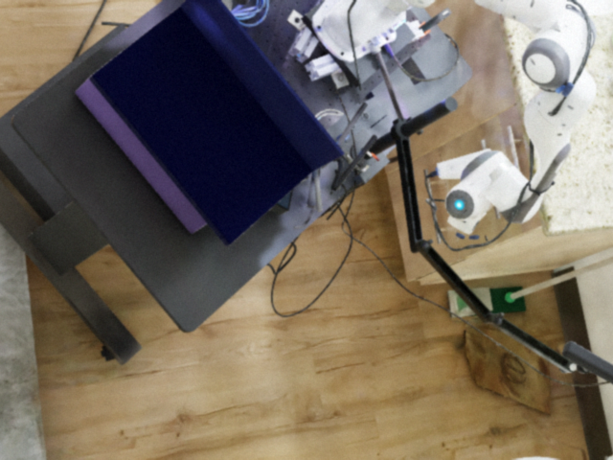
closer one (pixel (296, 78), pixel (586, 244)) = pixel (296, 78)
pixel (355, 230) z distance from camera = 4.89 m
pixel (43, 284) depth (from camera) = 4.47 m
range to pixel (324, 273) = 4.82 m
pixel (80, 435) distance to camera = 4.42 m
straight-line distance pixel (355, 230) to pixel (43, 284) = 0.91 m
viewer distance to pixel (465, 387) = 4.93 m
